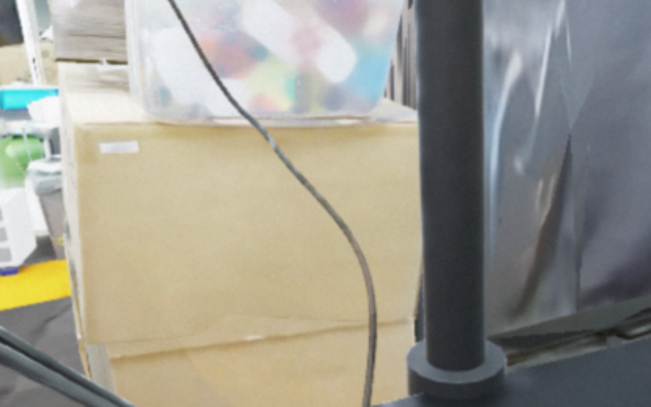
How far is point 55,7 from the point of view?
130.0 cm

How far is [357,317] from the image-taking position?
4.096 feet

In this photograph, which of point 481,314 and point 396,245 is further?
point 396,245

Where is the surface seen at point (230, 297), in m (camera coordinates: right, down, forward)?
(-0.150, 0.149, 1.138)

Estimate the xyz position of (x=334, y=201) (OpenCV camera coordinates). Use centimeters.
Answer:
(1.5, -0.4, 115.9)

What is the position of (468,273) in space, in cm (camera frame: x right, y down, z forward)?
(7.9, 3.9, 39.1)

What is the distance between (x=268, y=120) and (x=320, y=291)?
1.016ft

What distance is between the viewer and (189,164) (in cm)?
105.6

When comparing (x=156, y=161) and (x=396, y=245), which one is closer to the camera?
(x=156, y=161)

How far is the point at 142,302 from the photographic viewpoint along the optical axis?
1.080 metres

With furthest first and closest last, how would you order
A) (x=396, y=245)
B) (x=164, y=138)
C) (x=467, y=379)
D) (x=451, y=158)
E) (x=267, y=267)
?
1. (x=396, y=245)
2. (x=267, y=267)
3. (x=164, y=138)
4. (x=467, y=379)
5. (x=451, y=158)

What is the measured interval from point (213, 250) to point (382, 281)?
12.31 inches

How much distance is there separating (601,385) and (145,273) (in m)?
0.795

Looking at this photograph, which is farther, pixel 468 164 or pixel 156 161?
pixel 156 161

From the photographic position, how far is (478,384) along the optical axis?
39.7cm

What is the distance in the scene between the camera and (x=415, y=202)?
1214mm

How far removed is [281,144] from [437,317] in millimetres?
721

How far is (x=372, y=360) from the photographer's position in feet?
1.308

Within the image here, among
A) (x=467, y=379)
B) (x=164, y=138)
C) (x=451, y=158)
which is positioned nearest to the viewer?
(x=451, y=158)

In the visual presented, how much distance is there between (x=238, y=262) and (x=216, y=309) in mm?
84

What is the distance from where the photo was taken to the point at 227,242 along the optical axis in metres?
1.110

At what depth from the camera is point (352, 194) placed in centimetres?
116.7

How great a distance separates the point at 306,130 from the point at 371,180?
14.6cm
